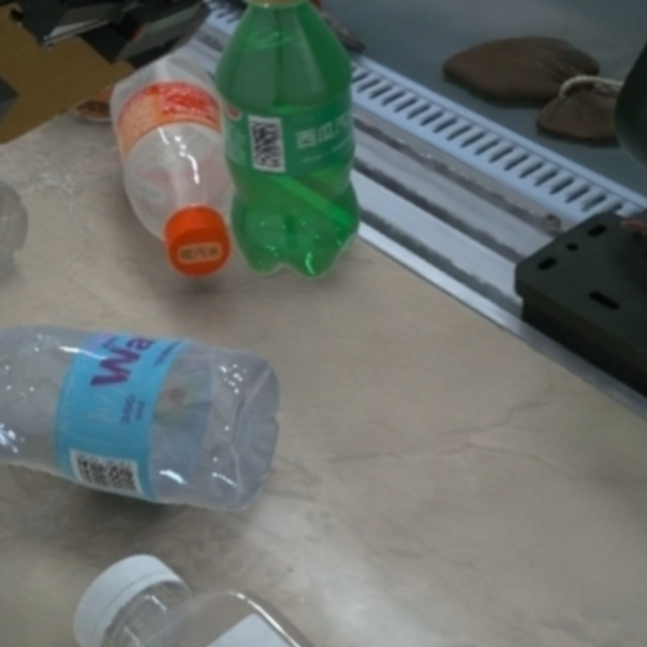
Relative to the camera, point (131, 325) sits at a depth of 24 inches.
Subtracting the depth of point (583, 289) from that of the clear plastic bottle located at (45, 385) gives -3 inches.
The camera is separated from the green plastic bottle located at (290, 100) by 22 inches.
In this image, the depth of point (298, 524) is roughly 20 inches.
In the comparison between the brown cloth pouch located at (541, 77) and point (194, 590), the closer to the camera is point (194, 590).
